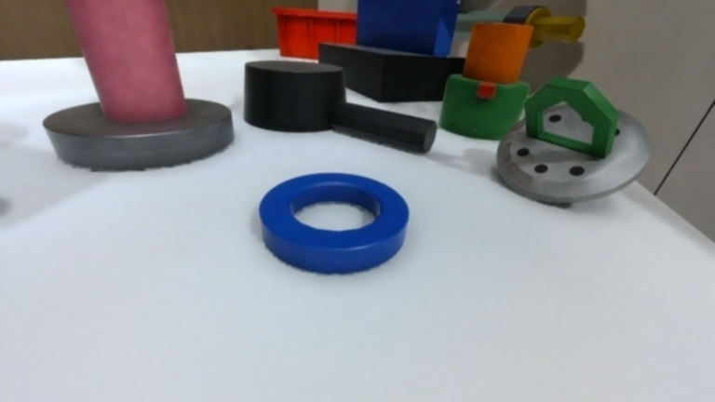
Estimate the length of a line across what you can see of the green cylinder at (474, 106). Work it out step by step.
Real size ~ 4.2 cm
Opposite edges: (442, 103), (522, 112)
Size in the image = sqrt((522 - 442)**2 + (112 - 103)**2) = 81 px
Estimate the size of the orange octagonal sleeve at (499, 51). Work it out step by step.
Real size ~ 2.8 cm
Opposite edges: (468, 45), (523, 57)
Size in the image = sqrt((523 - 468)**2 + (57 - 45)**2) = 56 px
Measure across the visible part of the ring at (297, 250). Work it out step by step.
Real size ~ 3.4 cm
Opposite edges: (260, 223), (407, 223)
Size in the image = 407 - 260 = 147 px
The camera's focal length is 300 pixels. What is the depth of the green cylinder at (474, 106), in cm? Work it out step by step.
Depth = focal length * real size / size in the image = 300 * 4.2 / 81 = 15.6 cm
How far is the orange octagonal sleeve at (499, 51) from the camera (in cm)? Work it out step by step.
Depth = focal length * real size / size in the image = 300 * 2.8 / 56 = 15.0 cm
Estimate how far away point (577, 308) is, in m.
0.060
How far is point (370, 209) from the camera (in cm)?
8.5
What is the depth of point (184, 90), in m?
0.220
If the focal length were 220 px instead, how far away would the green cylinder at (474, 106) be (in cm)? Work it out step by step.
Depth = focal length * real size / size in the image = 220 * 4.2 / 81 = 11.4 cm
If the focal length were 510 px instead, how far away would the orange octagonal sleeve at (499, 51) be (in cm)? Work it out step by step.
Depth = focal length * real size / size in the image = 510 * 2.8 / 56 = 25.5 cm
